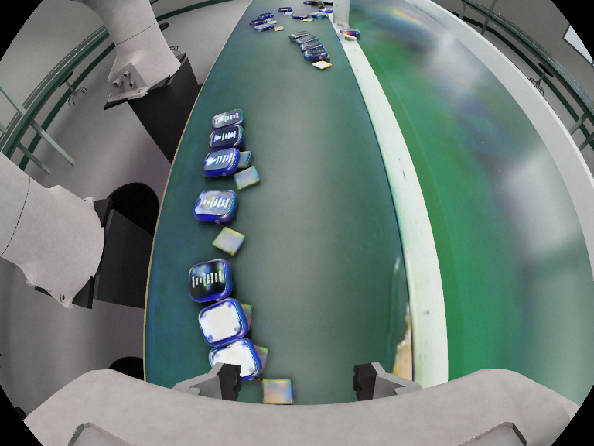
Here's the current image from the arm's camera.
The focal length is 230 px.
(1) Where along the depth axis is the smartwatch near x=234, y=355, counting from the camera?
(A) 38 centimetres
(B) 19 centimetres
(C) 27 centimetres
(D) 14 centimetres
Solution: (B) 19 centimetres
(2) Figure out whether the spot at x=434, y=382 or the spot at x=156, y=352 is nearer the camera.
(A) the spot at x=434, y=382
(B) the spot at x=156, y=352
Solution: (A) the spot at x=434, y=382
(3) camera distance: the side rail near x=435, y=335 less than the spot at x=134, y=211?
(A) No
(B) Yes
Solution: (B) Yes
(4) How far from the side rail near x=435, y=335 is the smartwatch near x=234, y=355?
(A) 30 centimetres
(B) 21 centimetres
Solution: (B) 21 centimetres
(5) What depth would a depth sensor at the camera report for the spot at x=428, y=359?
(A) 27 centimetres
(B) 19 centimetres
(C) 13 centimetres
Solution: (B) 19 centimetres
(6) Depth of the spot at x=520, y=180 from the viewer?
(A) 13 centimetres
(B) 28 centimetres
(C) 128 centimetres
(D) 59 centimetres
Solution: (B) 28 centimetres
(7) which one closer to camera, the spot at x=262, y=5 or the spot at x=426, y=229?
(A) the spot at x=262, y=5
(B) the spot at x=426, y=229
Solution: (B) the spot at x=426, y=229
